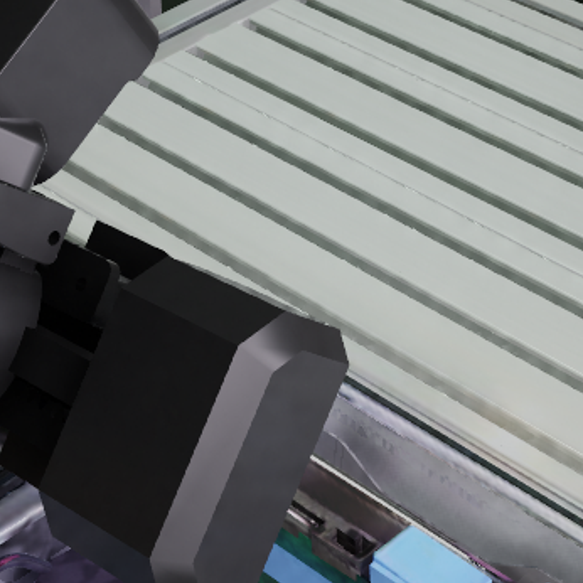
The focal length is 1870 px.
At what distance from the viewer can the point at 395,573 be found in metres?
0.433

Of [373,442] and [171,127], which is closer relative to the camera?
[373,442]

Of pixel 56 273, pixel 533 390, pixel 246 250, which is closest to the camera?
pixel 56 273

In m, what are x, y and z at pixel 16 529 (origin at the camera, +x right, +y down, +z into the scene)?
(-0.071, 0.061, 0.480)

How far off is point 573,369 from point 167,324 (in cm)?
45.8

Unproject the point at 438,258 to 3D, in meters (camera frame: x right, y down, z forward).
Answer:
(0.067, -0.015, 0.859)

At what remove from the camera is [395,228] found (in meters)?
0.879

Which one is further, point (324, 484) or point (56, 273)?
point (324, 484)

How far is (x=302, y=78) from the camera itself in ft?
3.246

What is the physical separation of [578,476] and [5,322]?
1.314ft

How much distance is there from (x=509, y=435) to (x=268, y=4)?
0.380 metres

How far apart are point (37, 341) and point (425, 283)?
0.470 m

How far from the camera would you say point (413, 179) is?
0.911 meters

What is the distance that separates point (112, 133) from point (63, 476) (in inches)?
23.47

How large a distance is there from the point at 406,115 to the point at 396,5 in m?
0.115

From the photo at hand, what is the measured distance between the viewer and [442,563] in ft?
1.424

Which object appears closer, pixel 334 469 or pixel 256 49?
pixel 334 469

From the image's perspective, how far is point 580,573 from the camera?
0.482 metres

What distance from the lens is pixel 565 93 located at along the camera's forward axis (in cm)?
97.1

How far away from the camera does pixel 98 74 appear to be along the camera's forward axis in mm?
388

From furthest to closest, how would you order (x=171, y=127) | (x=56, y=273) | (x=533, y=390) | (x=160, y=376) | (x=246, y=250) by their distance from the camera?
(x=171, y=127), (x=246, y=250), (x=533, y=390), (x=56, y=273), (x=160, y=376)

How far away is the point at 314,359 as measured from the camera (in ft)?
1.174

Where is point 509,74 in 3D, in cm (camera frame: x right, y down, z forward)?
(11.4, -11.4, 98.7)
